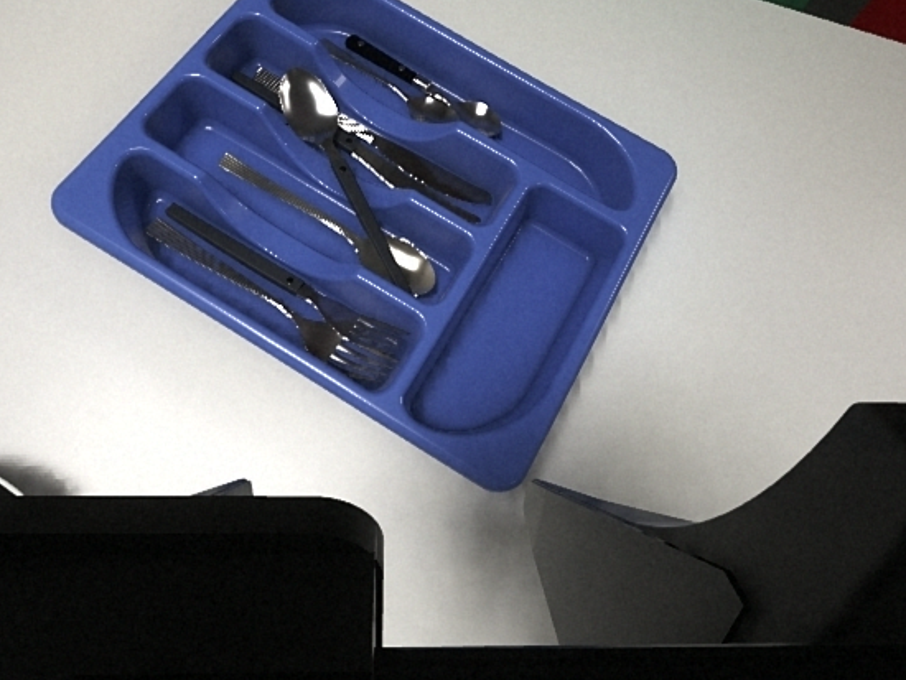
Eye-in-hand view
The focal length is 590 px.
The sideways correction needed to align the end effector with the knife at pixel (473,193) is 6 centimetres to the right.
The z-distance from the camera to the fork at pixel (325,336) is 41 centimetres.
For the fingertips to be even with the blue tray at pixel (546,303), the arm must advance 26 centimetres.
The fingertips would come level with the steel teaspoon at pixel (417,106) after a forward move of 38 centimetres.
The range from the camera to the silver spoon at pixel (308,122) is 45 centimetres.
